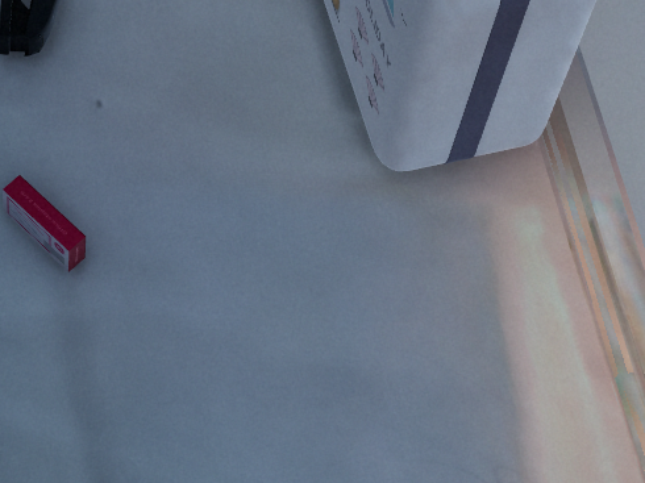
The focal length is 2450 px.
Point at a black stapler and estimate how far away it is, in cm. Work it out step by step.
Position in the image: (21, 30)
Opposite edges: (29, 7), (29, 54)
Apparent size = 54 − 7 = 47 px
Actual size ≈ 3.4 cm
Distance = focal length × actual size / apparent size = 2450 × 3.4 / 47 = 177.2 cm
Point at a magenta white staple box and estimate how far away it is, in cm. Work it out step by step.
Position in the image: (45, 223)
Opposite edges: (5, 187), (82, 259)
Apparent size = √((82 − 5)² + (259 − 187)²) = 105 px
Actual size ≈ 7.5 cm
Distance = focal length × actual size / apparent size = 2450 × 7.5 / 105 = 175.0 cm
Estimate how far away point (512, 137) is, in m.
1.743
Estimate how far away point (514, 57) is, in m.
1.628
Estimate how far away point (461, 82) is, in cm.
164.0
